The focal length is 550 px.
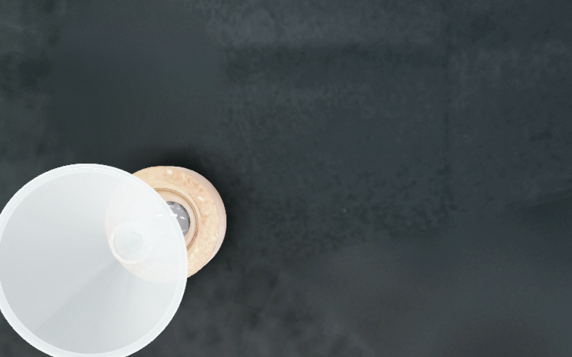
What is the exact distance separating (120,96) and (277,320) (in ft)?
0.654

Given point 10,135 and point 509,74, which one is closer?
point 509,74

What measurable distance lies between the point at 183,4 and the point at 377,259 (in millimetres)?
230

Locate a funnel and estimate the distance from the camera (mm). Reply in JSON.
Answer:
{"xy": [64, 288], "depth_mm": 276}

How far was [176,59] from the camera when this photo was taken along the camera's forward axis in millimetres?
398

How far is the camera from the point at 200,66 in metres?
0.397

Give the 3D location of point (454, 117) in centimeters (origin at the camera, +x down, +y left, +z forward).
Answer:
(-4.3, -11.8, 38.6)

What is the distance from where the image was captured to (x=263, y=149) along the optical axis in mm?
396

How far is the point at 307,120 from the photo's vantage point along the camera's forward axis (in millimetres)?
393

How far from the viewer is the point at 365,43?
0.389 m

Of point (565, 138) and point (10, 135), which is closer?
point (565, 138)

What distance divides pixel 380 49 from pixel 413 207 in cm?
11.4

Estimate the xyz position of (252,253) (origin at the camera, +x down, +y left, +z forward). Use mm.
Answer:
(55, 24, 398)

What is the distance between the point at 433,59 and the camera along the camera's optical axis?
1.268ft

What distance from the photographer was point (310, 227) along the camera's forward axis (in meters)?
0.395

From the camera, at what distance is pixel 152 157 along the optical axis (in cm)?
40.1

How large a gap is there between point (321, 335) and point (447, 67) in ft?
0.691
